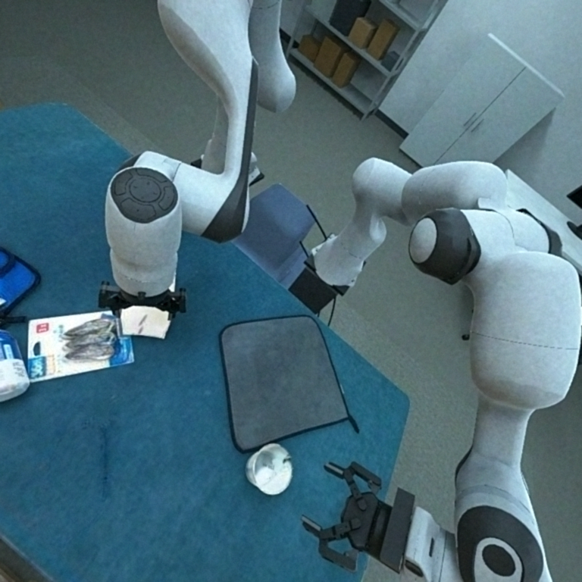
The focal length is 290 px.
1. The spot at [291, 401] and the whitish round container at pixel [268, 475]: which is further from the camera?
The more distant is the spot at [291, 401].
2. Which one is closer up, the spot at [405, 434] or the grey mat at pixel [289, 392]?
The grey mat at pixel [289, 392] sits closer.
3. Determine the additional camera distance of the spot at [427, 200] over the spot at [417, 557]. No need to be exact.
Roughly 6 in farther from the camera.
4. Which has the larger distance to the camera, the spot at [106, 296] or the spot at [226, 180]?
The spot at [106, 296], it's more distant.
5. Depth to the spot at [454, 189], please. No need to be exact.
Maybe 18 in.
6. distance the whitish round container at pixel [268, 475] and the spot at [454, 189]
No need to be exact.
They're about 25 in apart.
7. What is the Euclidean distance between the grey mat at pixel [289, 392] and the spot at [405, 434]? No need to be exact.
Approximately 48 in.
